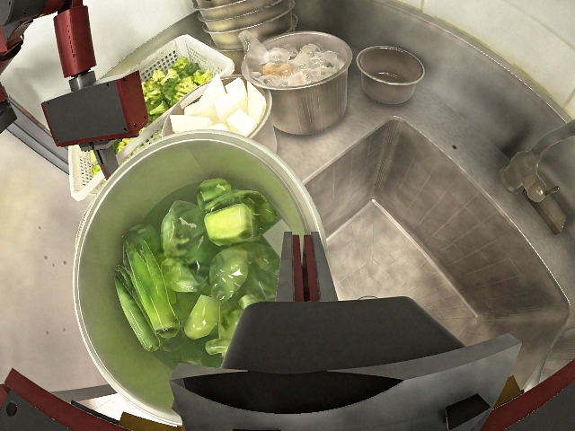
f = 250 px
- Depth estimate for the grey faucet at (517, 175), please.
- 28.5 cm from the camera.
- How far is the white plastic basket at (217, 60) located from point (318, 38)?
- That's roughly 19.3 cm.
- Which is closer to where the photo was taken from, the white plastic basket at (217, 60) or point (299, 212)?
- Pretty sure it's point (299, 212).
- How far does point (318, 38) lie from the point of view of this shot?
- Its depth is about 37.7 cm.
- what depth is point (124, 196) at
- I'd estimate 15.3 cm.
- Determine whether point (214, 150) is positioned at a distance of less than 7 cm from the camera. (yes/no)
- No.
